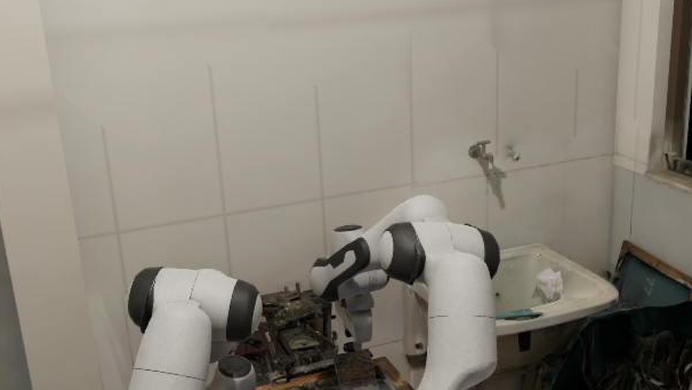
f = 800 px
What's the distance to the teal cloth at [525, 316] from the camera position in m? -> Roughly 2.43 m.
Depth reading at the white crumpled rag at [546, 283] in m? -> Approximately 2.81 m.
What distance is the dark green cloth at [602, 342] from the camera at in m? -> Roughly 2.47 m from the viewpoint.
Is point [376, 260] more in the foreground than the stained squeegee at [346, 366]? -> Yes.
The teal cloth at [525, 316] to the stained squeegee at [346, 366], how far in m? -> I get 0.68 m.
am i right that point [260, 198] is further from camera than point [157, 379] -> Yes.
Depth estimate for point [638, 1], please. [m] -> I'd estimate 2.77 m.
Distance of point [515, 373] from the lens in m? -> Point [515, 373] sits about 2.84 m away.
